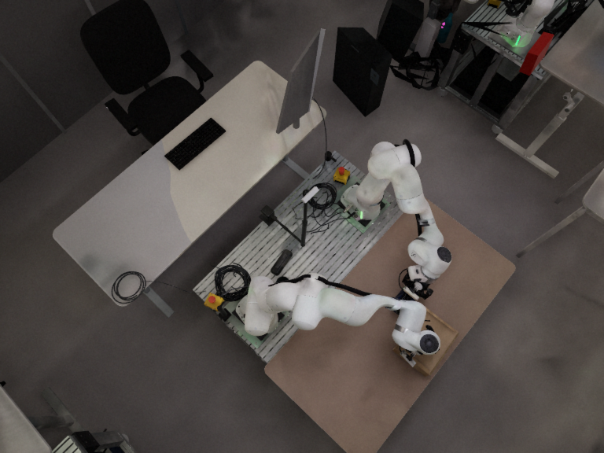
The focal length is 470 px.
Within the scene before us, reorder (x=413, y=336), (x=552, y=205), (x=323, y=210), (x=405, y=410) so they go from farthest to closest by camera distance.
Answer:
1. (x=552, y=205)
2. (x=323, y=210)
3. (x=405, y=410)
4. (x=413, y=336)

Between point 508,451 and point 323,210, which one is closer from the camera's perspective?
point 323,210

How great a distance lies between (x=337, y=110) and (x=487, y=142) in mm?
1186

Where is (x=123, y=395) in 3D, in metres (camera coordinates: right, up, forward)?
(-1.115, -1.061, 2.912)

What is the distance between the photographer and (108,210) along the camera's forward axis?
2.548m

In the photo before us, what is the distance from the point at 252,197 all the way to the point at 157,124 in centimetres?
82.3

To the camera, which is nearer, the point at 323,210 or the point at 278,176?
the point at 323,210

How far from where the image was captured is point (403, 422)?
2.860m

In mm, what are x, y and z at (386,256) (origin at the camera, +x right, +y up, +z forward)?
(424, -152, 2331)

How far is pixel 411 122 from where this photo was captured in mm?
3651

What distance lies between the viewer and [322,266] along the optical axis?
2.462 metres

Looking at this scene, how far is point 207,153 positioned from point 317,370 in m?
1.358

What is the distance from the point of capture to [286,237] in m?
2.521

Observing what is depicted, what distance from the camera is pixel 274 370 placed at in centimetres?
213.1

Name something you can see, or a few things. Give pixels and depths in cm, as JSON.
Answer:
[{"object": "keyboard", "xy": [200, 140], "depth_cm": 268.7}]

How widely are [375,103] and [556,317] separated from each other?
1.985 meters

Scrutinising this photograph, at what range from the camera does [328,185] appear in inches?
102.56

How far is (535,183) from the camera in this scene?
345.8cm
